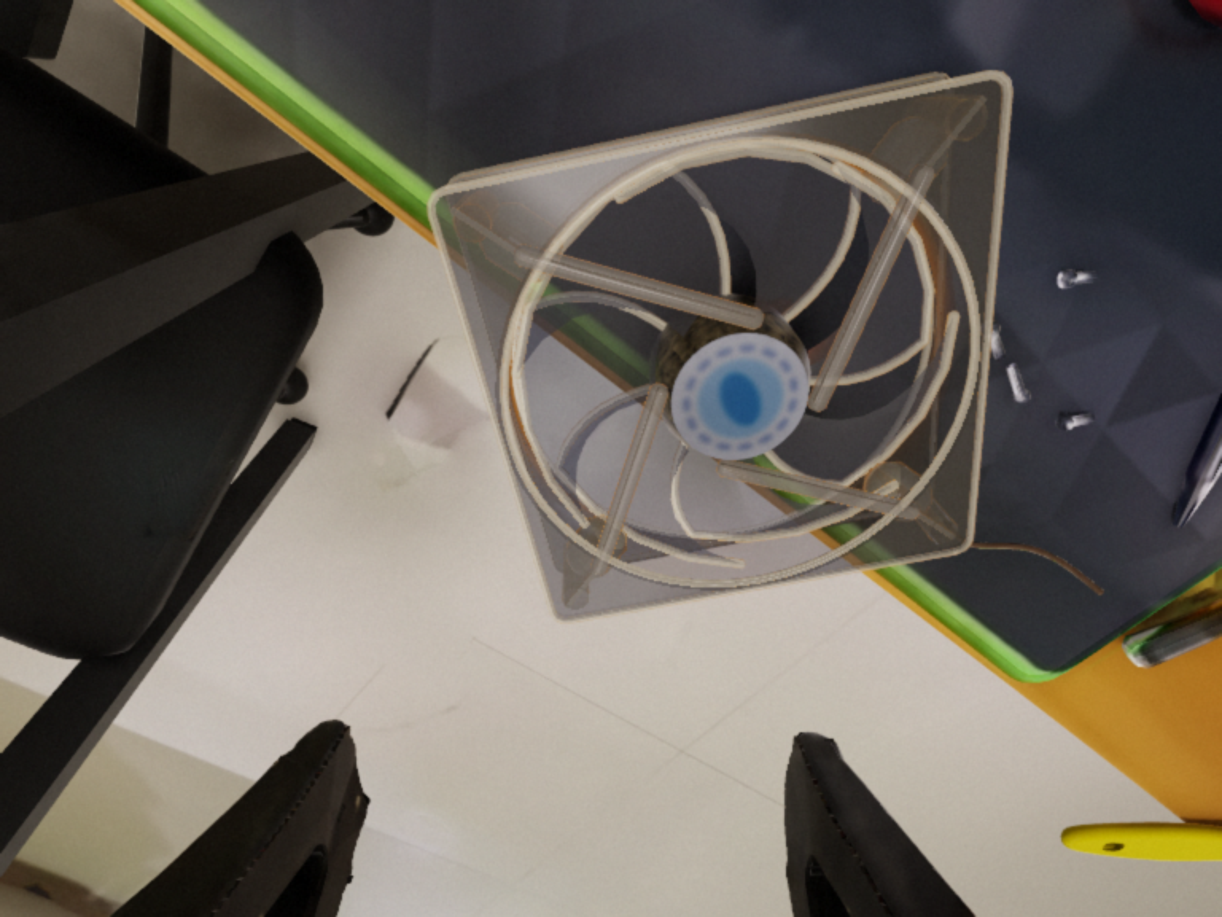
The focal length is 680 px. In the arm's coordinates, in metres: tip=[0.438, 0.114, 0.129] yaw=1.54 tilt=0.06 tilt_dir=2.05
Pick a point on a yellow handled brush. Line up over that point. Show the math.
Yellow handled brush: pixel (1165, 847)
Where the gripper would land: (573, 446)
Offset right in the image ≈ 0.268 m
Offset up in the image ≈ -0.210 m
Image right, in the arm's axes = (cos(yaw), sin(yaw)) = (cos(1.54), sin(1.54)) = (0.031, 1.000)
Image up, in the arm's axes = (-sin(yaw), cos(yaw)) = (-1.000, 0.031)
Move = offset right · image right + offset up · image up = 0.268 · (0.031, 1.000) + (-0.210) · (-1.000, 0.031) = (0.218, 0.261) m
Target = tip + move = (0.438, 0.114) + (0.218, 0.261) = (0.656, 0.375) m
Distance to move = √(0.218² + 0.261²) = 0.340 m
Already lined up (within 0.02 m)? 0.340 ≥ 0.02, so no
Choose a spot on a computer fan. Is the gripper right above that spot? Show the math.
Computer fan: pixel (619, 394)
Where the gripper would land: (573, 446)
Offset right in the image ≈ 0.012 m
Offset up in the image ≈ 0.014 m
Image right, in the arm's axes = (cos(yaw), sin(yaw)) = (cos(1.54), sin(1.54)) = (0.031, 1.000)
Image up, in the arm's axes = (-sin(yaw), cos(yaw)) = (-1.000, 0.031)
Move = offset right · image right + offset up · image up = 0.012 · (0.031, 1.000) + 0.014 · (-1.000, 0.031) = (-0.014, 0.012) m
Target = tip + move = (0.438, 0.114) + (-0.014, 0.012) = (0.424, 0.126) m
Distance to move = √((-0.014)² + 0.012²) = 0.018 m
Lined up (within 0.02 m)? 0.018 < 0.02, so yes
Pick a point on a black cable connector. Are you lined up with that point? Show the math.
Black cable connector: pixel (1146, 640)
Where the gripper would land: (573, 446)
Offset right in the image ≈ 0.201 m
Offset up in the image ≈ -0.081 m
Image right, in the arm's axes = (cos(yaw), sin(yaw)) = (cos(1.54), sin(1.54)) = (0.031, 1.000)
Image up, in the arm's axes = (-sin(yaw), cos(yaw)) = (-1.000, 0.031)
Move = offset right · image right + offset up · image up = 0.201 · (0.031, 1.000) + (-0.081) · (-1.000, 0.031) = (0.087, 0.198) m
Target = tip + move = (0.438, 0.114) + (0.087, 0.198) = (0.525, 0.312) m
Distance to move = √(0.087² + 0.198²) = 0.216 m
Lined up (within 0.02 m)? 0.216 ≥ 0.02, so no
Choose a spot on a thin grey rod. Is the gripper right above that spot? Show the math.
Thin grey rod: pixel (1197, 470)
Where the gripper would land: (573, 446)
Offset right in the image ≈ 0.192 m
Offset up in the image ≈ -0.015 m
Image right, in the arm's axes = (cos(yaw), sin(yaw)) = (cos(1.54), sin(1.54)) = (0.031, 1.000)
Image up, in the arm's axes = (-sin(yaw), cos(yaw)) = (-1.000, 0.031)
Move = offset right · image right + offset up · image up = 0.192 · (0.031, 1.000) + (-0.015) · (-1.000, 0.031) = (0.021, 0.192) m
Target = tip + move = (0.438, 0.114) + (0.021, 0.192) = (0.459, 0.306) m
Distance to move = √(0.021² + 0.192²) = 0.193 m
Lined up (within 0.02 m)? 0.193 ≥ 0.02, so no
